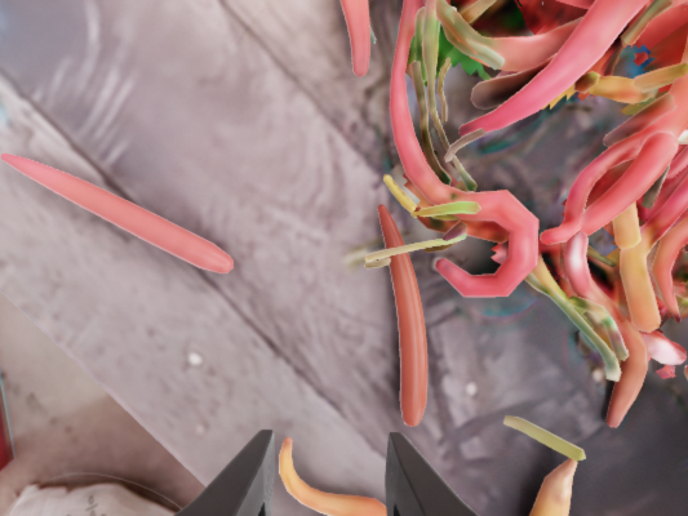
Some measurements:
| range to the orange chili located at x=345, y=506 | 15.5 cm |
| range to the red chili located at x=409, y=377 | 14.8 cm |
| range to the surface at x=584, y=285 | 14.6 cm |
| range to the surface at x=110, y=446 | 91.3 cm |
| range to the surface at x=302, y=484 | 15.5 cm |
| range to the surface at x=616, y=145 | 13.6 cm |
